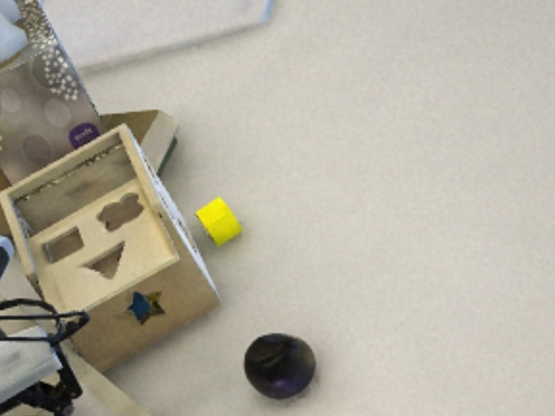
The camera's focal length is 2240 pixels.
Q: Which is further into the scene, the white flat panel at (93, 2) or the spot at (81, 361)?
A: The white flat panel at (93, 2)
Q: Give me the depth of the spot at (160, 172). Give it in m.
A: 2.29 m
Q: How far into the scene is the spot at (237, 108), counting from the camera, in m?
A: 2.32 m
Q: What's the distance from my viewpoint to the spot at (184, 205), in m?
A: 2.24 m
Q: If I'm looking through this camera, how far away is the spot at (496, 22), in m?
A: 2.24 m
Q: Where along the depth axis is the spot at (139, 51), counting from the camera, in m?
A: 2.45 m
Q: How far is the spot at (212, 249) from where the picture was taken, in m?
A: 2.17 m
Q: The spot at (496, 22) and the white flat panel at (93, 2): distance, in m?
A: 0.55 m
